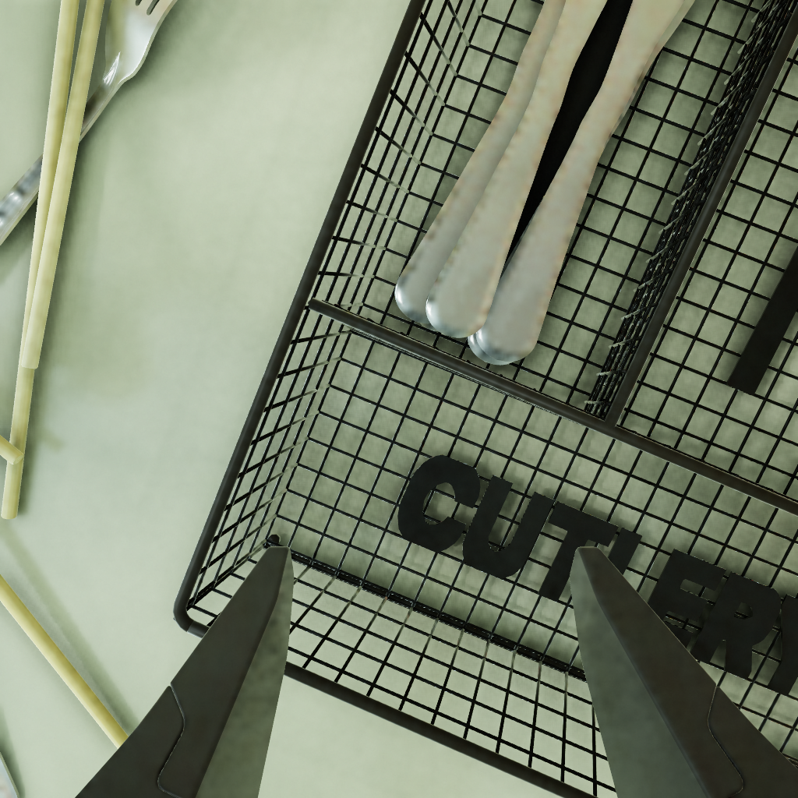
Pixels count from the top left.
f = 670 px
Measured at the fingertips, my distance to the point at (x=74, y=358) is 16.0 centimetres.
I need to move sideways to line up with the silver knife at (x=476, y=270), and the move is 1.7 centimetres right.
The side-to-side move that centers the gripper on the silver fork at (x=127, y=19) is 9.2 centimetres left.
The distance from the fingertips to the bamboo chopstick at (x=60, y=61) is 19.5 centimetres.
The forward distance from the fingertips along the tool axis to the silver fork at (x=127, y=19) is 15.2 centimetres.
